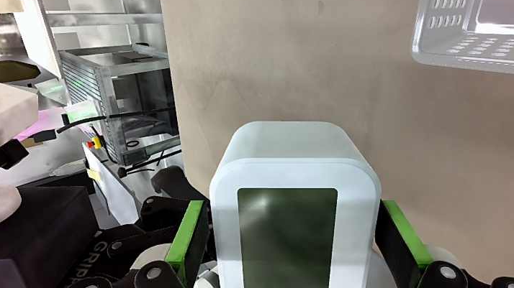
| point [397, 171] ahead of fingertips along the tool axis | 5.2 inches. |
| vertical aim offset for point [87, 240], gripper frame | 1.4 inches down. |
| point [494, 141] approach depth from the gripper tips | 3.2 inches. |
